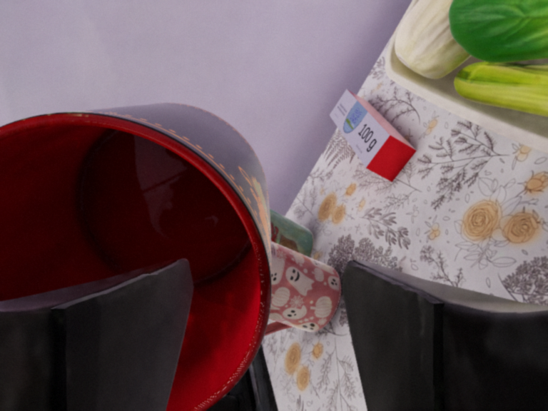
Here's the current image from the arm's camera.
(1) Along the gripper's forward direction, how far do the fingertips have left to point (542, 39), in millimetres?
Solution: ~238 mm
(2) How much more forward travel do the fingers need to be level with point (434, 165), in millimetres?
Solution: ~300 mm
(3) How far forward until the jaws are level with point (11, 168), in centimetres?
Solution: ~3.9 cm
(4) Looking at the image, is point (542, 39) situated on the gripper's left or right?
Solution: right
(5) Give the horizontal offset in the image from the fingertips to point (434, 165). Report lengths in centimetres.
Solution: 17.7 cm to the right
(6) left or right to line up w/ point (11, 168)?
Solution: left
